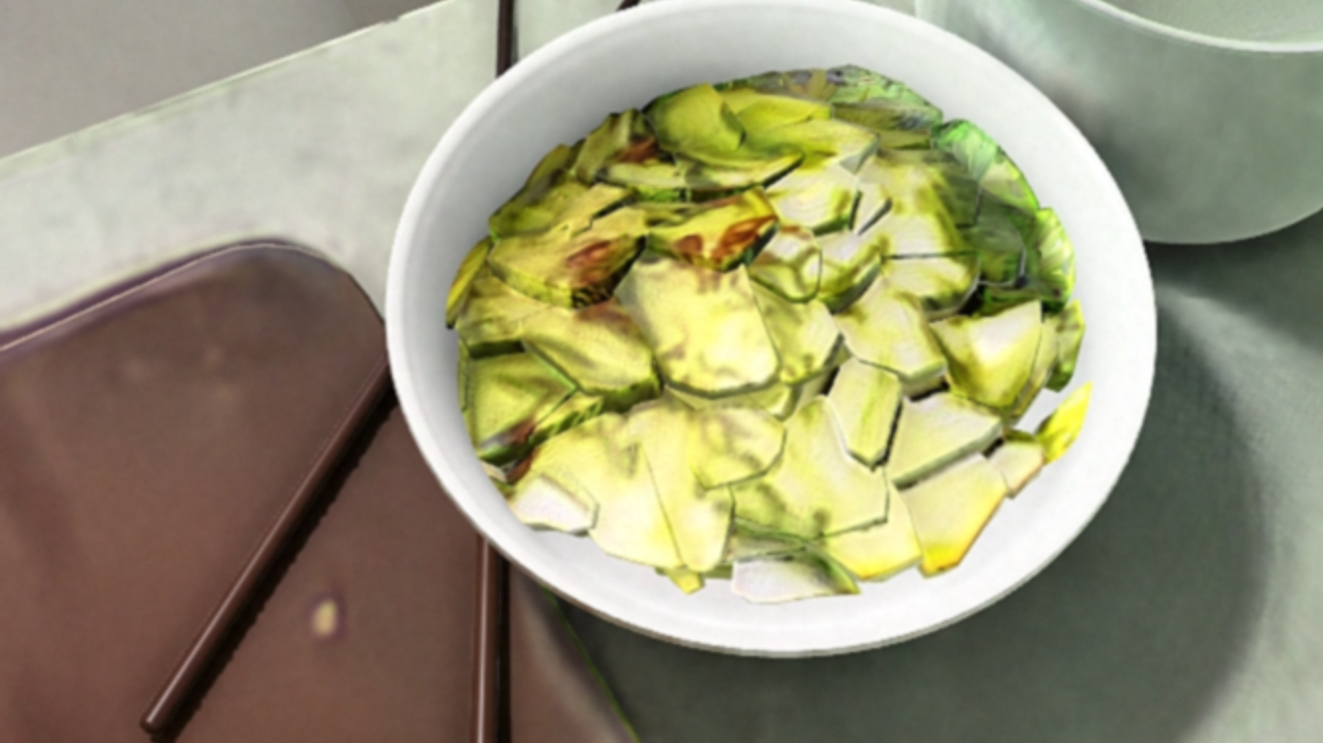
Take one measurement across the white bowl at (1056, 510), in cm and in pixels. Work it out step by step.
Physical size ≈ 17.4 cm
Opposite edges: (386, 322), (1156, 322)
Size in the image = 1156 - 386 = 770 px
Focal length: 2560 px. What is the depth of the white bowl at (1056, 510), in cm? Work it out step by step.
Depth = focal length · physical size / size in the image = 2560 · 17.4 / 770 = 57.8 cm
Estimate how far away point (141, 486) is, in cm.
60.8
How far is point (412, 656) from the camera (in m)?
0.59
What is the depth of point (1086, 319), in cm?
60.0
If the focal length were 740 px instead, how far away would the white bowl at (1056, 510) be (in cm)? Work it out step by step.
Depth = focal length · physical size / size in the image = 740 · 17.4 / 770 = 16.7 cm
